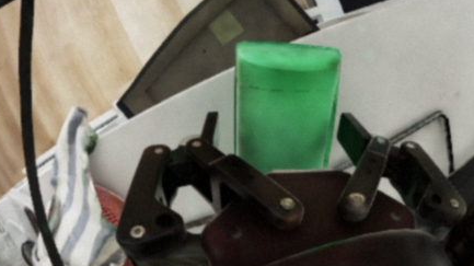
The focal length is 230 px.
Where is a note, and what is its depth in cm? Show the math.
Position in the image: (222, 26)
Edges: (215, 35), (236, 20)
Size in pixels = √((236 − 215)² + (35 − 20)²) = 26 px
Real size ≈ 4.7 cm
Depth = focal length × real size ÷ size in pixels = 230 × 4.7 ÷ 26 = 41.6 cm
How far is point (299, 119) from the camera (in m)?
0.149
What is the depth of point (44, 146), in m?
0.905
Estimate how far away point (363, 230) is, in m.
0.067
